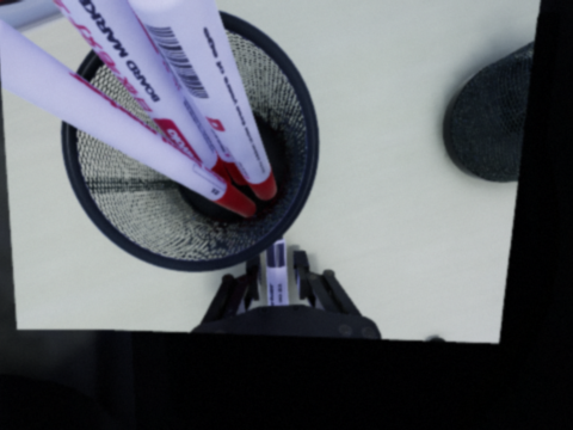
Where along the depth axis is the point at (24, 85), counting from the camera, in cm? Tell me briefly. The point at (24, 85) sits about 5.6 cm away.
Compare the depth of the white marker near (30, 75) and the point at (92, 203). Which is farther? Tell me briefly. The point at (92, 203) is further away.
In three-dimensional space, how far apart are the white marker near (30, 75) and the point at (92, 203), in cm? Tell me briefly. It's about 4.1 cm.
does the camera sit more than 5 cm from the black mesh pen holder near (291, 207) Yes
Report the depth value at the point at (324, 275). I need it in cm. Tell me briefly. Estimated at 15.2 cm.
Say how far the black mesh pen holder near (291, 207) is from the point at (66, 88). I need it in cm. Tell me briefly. Around 7.6 cm.
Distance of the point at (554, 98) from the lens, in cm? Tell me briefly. Close to 1.3 cm.
